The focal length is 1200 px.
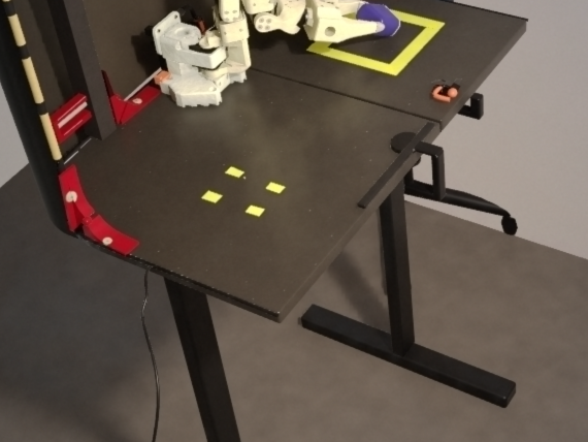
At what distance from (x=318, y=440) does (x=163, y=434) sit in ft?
0.902

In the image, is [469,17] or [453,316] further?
[453,316]

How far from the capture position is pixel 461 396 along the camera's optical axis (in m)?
2.085

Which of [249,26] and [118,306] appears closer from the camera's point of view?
[249,26]

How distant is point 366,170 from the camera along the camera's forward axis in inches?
56.09

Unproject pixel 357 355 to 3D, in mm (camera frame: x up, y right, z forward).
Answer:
(-245, 116, 2182)

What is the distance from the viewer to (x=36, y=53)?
148.3 centimetres

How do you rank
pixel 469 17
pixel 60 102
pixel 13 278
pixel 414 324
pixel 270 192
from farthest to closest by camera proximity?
pixel 13 278, pixel 414 324, pixel 469 17, pixel 60 102, pixel 270 192

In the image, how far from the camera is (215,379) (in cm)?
157.9

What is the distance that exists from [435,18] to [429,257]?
30.89 inches

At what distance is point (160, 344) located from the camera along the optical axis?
7.415ft

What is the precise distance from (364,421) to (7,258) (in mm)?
878

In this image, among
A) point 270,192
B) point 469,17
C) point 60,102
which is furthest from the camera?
point 469,17

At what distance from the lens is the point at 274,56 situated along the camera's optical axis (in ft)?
5.340

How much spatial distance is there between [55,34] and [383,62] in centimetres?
42.7

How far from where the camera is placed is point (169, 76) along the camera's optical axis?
158.6 cm

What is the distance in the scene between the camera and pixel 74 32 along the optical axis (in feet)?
4.680

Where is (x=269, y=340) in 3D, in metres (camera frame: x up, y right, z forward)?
(-0.222, -0.045, 2.235)

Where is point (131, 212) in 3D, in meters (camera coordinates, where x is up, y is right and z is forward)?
(0.010, -0.193, 1.419)

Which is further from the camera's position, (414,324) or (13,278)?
(13,278)

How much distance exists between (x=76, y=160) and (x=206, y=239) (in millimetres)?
242

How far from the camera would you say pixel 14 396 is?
2206 mm

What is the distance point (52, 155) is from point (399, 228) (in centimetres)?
73.6
